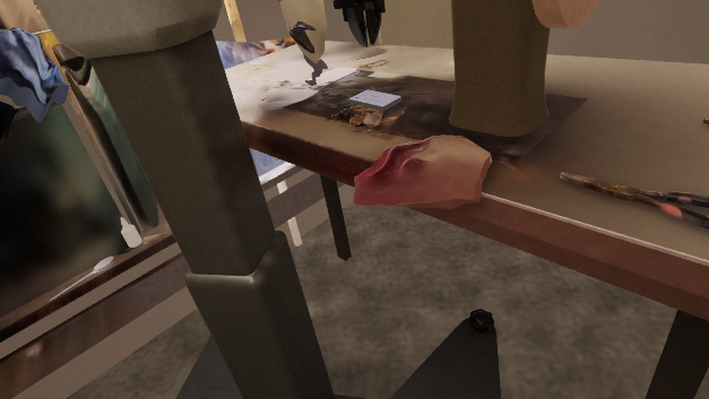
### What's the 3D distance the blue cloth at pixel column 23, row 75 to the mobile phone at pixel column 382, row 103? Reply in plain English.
Best guess: 707 millimeters.

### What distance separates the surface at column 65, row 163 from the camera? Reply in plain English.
I'd say 937 millimeters.

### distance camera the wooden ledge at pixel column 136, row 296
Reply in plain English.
Somewhere near 1067 millimeters.

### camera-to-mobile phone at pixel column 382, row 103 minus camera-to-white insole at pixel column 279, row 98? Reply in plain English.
My estimate is -115 millimeters.

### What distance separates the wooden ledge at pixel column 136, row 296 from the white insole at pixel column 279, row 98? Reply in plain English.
Approximately 658 millimeters.

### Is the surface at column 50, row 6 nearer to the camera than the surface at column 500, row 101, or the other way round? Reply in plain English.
It looks like the surface at column 50, row 6 is nearer.

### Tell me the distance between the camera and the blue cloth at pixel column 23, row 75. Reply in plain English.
817 millimeters or so.

